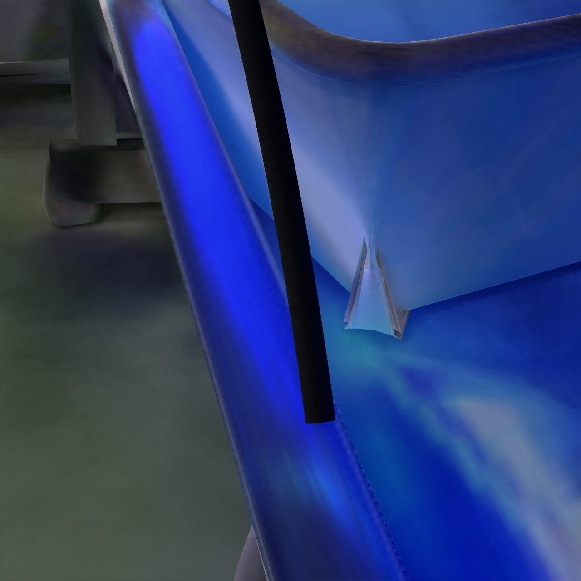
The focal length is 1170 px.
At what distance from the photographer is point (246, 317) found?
16.6 cm

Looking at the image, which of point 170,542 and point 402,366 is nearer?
point 402,366

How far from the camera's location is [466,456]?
0.239 meters

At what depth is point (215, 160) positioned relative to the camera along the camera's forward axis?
0.209m

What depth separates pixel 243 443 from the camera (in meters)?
0.145

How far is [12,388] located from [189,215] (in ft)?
2.888

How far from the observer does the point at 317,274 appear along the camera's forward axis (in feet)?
0.973

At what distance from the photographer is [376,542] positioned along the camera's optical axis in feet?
0.429

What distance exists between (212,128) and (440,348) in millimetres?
82

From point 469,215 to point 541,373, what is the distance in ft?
0.132

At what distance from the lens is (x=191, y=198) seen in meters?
0.196

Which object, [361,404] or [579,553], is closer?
[579,553]

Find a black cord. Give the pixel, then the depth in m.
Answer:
[301,324], 0.132 m

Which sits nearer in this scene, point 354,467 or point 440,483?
point 354,467

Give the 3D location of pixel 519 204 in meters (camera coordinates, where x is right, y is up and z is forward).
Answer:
(0.051, 0.019, 0.262)

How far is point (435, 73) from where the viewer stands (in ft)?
0.670

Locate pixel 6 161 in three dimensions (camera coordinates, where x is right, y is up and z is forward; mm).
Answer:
(-342, 155, 1407)

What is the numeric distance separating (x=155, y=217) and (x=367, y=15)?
99.2 cm
